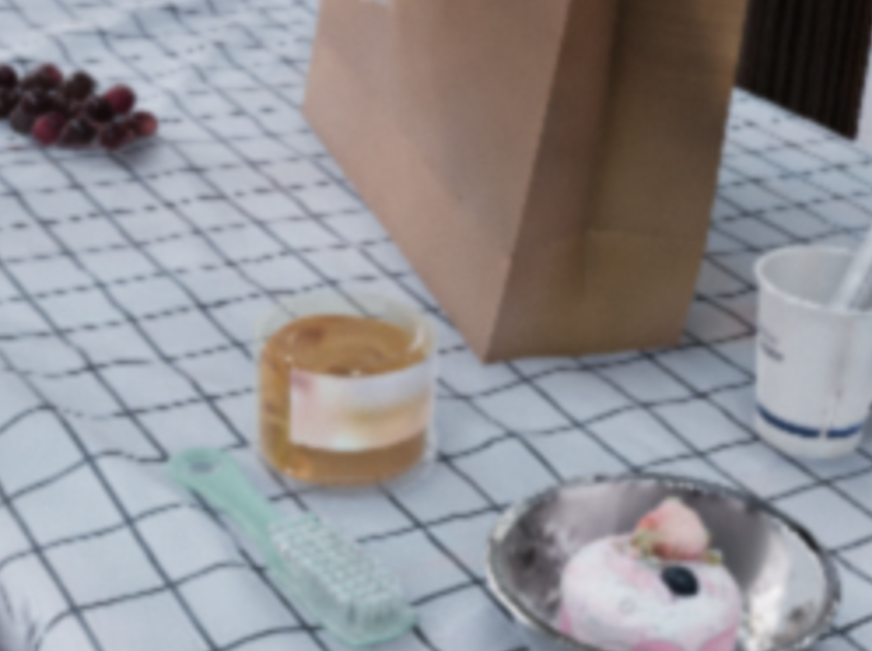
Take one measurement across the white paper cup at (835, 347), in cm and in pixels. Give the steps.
True size ≈ 10.4 cm
Edge pixels: (835, 248), (835, 457)
Size in the image = 457 − 248 = 209 px
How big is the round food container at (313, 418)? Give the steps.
True size ≈ 7.9 cm
Edge pixels: (252, 383), (433, 383)
Size in the image = 433 − 252 = 181 px
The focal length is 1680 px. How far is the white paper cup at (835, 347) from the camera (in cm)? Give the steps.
Distance = focal length × true size / size in the image = 1680 × 10.4 / 209 = 83.6 cm
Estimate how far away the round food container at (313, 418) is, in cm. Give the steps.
Distance = focal length × true size / size in the image = 1680 × 7.9 / 181 = 73.3 cm
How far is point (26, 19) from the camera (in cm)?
132.6
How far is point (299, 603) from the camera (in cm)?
66.6
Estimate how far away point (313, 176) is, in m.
1.08
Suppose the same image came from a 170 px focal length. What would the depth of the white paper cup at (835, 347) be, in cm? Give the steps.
Distance = focal length × true size / size in the image = 170 × 10.4 / 209 = 8.5 cm
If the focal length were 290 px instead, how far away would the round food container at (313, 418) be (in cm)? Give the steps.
Distance = focal length × true size / size in the image = 290 × 7.9 / 181 = 12.7 cm
